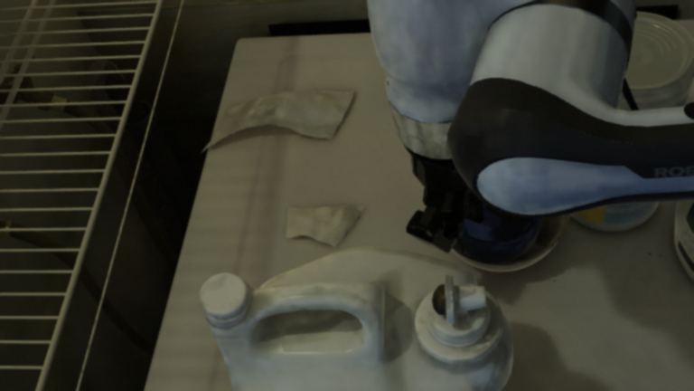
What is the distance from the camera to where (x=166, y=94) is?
4.559 ft

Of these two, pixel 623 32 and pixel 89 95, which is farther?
pixel 89 95

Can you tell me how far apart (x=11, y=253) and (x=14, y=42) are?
1.308 ft

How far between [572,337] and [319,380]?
32.3cm

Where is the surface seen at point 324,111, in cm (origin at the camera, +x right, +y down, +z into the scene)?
(-2.8, -10.6, 100.4)

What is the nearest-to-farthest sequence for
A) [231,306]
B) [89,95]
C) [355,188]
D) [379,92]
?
[231,306], [355,188], [379,92], [89,95]

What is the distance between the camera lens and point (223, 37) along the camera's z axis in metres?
1.270

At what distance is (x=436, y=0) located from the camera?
0.498 meters

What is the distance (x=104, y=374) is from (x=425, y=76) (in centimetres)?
96.2

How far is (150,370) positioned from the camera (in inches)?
33.05

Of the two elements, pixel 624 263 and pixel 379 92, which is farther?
pixel 379 92

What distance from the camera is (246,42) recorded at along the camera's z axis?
1.124 m

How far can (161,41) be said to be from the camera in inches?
50.74

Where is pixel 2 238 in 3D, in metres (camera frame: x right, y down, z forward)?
(-0.449, 0.056, 1.034)

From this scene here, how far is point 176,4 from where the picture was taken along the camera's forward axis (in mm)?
1229

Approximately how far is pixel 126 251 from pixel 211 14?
45.7cm

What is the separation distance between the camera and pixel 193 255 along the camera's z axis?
91.9cm
